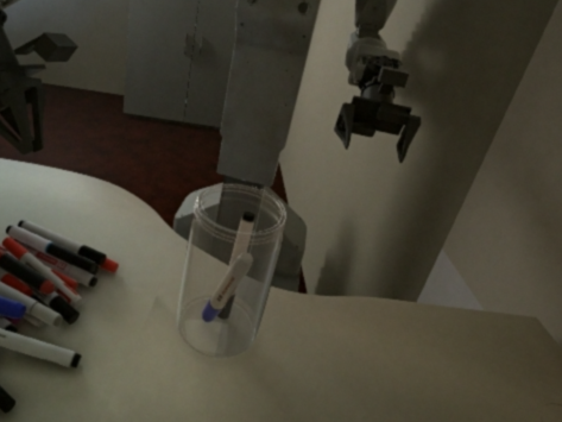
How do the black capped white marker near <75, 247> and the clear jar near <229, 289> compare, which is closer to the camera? the clear jar
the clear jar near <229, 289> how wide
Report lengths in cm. 9.5 centimeters
